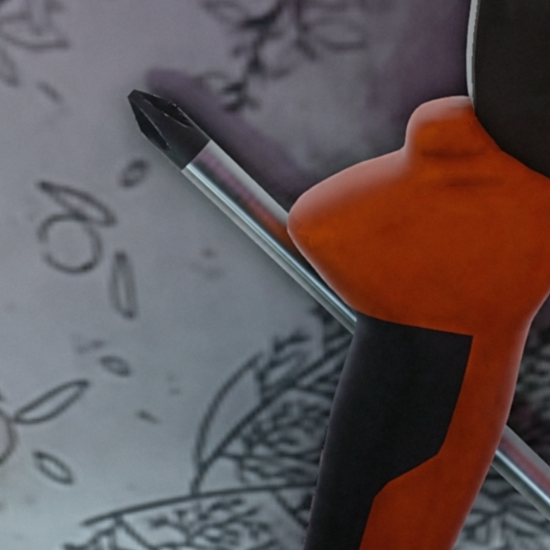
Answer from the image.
What's the camera depth reading for the spot at pixel (248, 518)? Tell me briefly. -> Depth: 4.2 inches.
Distance of the spot at pixel (40, 163) from camera < 2.1 inches? -> nope
At what distance from the camera does the spot at pixel (349, 299) appear? Tell me briefly. -> Depth: 2.8 inches.
What's the distance between the spot at pixel (248, 518) and the spot at pixel (473, 519)? Tell me briefly. -> Close to 1.0 inches.
If I drew a straight line from the spot at pixel (40, 163) to the spot at pixel (72, 312), how long would it be? Tell me briefly. -> 0.6 inches or so.
From the spot at pixel (497, 509), how far is the spot at pixel (349, 299)? Answer in a sentence. -> I'd say 1.9 inches.
Give the depth of the spot at pixel (72, 312) relative to the camera. Tell me briefly. -> About 3.9 inches.
How far away does the spot at pixel (473, 519) sit from the point where this was shot? Answer in a sentence. -> Its depth is about 4.2 inches.
